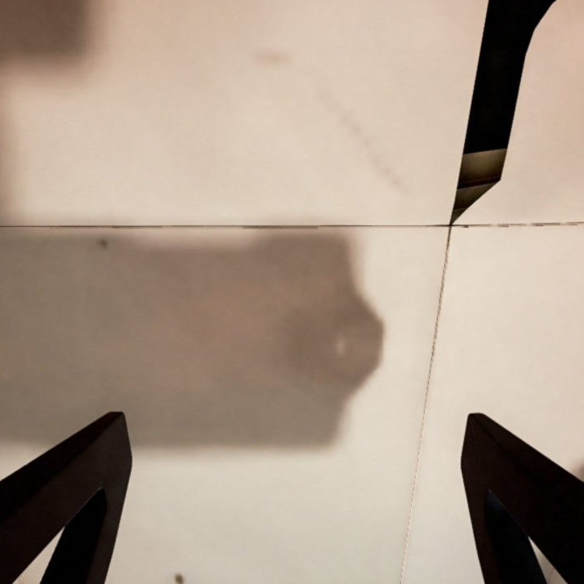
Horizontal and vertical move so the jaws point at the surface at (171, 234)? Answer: left 3.0 centimeters; up 3.1 centimeters
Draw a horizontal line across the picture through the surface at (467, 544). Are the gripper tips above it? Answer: yes
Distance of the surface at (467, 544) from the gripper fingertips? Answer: 10.9 centimeters
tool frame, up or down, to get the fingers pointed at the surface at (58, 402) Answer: down
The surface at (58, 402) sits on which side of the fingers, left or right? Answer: left
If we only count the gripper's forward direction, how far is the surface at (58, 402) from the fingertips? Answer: 3.7 centimeters
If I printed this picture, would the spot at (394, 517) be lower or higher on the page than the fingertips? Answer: lower
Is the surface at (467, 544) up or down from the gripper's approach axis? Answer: down
